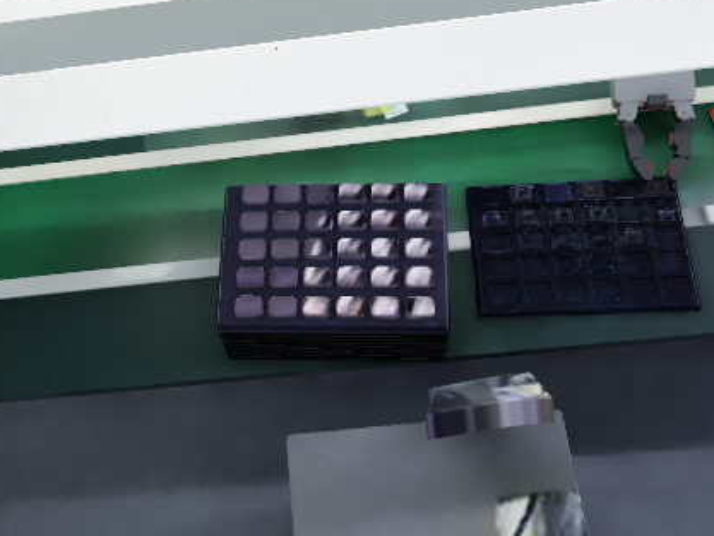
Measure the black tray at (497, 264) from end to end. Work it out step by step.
True size ≈ 47.0 cm
Edges: (471, 254), (688, 243)
Size in the image = √((688 − 471)² + (254 − 243)²) = 217 px
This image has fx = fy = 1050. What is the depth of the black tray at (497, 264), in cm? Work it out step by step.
Distance = focal length × true size / size in the image = 1050 × 47.0 / 217 = 227.4 cm
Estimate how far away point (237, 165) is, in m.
2.596
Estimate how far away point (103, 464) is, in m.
3.036
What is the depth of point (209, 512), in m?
2.927
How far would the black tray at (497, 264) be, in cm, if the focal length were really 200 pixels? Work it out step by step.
Distance = focal length × true size / size in the image = 200 × 47.0 / 217 = 43.3 cm
